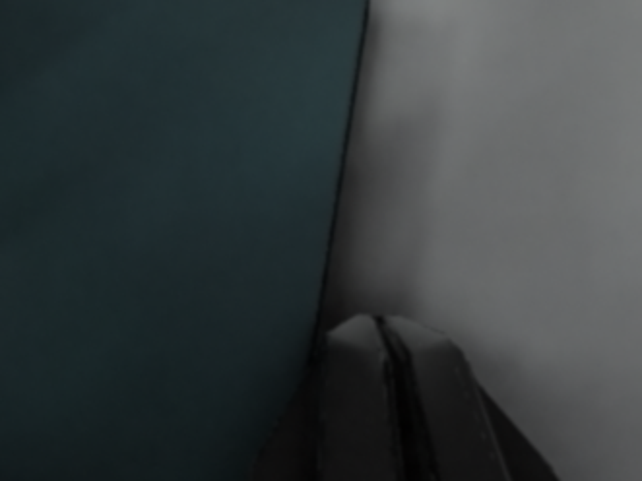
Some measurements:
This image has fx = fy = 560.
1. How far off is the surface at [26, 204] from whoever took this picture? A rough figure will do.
approximately 0.10 m
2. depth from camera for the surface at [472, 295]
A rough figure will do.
approximately 0.11 m
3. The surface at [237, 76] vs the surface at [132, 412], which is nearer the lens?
the surface at [132, 412]
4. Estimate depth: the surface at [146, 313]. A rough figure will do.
approximately 0.09 m
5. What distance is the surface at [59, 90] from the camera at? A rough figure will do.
approximately 0.11 m
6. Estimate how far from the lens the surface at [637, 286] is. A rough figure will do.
approximately 0.10 m
